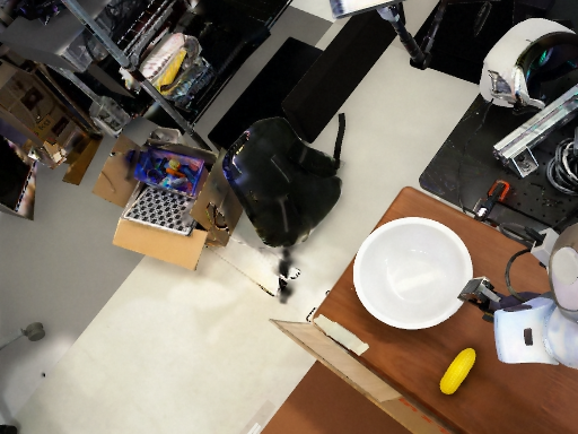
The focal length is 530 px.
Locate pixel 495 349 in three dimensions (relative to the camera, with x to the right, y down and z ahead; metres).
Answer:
(0.358, 0.230, 0.923)

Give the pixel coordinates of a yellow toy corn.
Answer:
(455, 380)

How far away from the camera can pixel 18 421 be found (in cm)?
206.6

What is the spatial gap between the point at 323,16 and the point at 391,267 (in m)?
1.701

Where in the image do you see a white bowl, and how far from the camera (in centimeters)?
(413,289), 100.5 centimeters

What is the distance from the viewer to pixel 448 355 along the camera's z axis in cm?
94.3

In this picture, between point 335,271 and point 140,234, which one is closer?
point 335,271

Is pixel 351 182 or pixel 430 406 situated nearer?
pixel 430 406

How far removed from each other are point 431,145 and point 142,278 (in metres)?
1.246

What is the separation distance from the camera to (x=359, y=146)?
2.075m

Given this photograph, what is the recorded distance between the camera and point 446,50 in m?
1.968

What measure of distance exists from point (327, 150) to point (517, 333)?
1.525 metres

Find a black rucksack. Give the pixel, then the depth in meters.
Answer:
(282,218), 1.848 meters

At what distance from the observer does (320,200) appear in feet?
6.200

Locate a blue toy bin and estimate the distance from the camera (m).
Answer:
[147,163], 2.118 m

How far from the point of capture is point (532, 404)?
0.873 metres

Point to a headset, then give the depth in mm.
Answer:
[506, 71], 1011 mm

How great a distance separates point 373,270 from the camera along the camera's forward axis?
40.19 inches

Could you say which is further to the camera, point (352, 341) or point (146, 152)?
point (146, 152)

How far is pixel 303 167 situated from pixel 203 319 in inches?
26.59

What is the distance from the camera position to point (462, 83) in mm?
2043

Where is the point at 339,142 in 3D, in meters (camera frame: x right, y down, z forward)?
(0.199, -0.293, 2.105)
